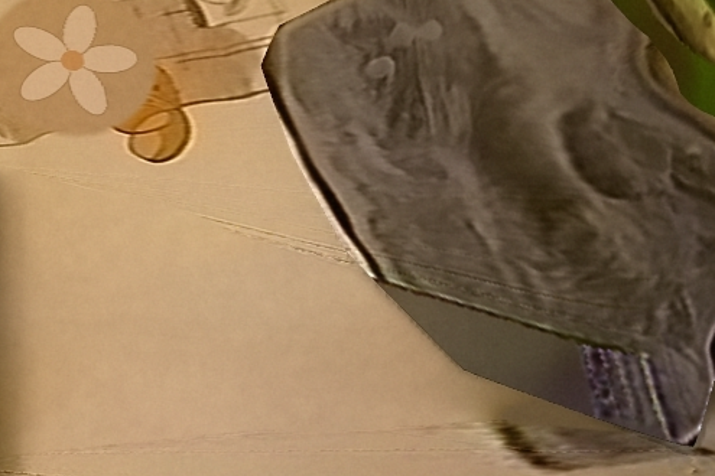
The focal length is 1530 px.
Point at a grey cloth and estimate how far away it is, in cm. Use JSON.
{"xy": [483, 163], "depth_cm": 143.8}
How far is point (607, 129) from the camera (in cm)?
144.1
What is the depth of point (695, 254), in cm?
140.7
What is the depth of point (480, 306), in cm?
139.8
